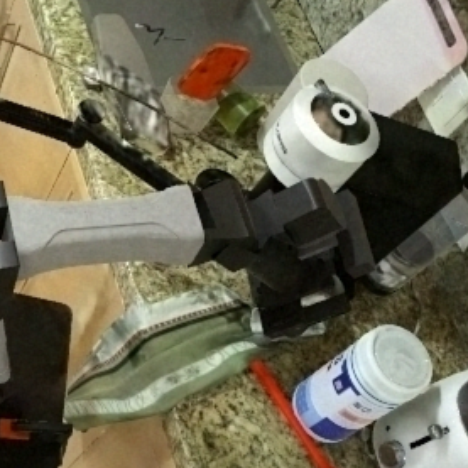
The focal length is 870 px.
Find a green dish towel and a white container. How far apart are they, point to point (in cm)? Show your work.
Green dish towel: at (181, 333), depth: about 133.3 cm
White container: at (347, 402), depth: about 122.9 cm
Gap across the image: about 24.5 cm
Depth gap = 133.3 - 122.9 = 10.4 cm
Total distance = sqrt(gap across the image^2 + depth gap^2) = sqrt(24.5^2 + 10.4^2) = 26.6 cm
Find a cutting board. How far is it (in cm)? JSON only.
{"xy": [384, 44], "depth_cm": 158.5}
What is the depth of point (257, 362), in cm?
134.2
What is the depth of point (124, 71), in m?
1.533
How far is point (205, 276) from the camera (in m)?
1.413
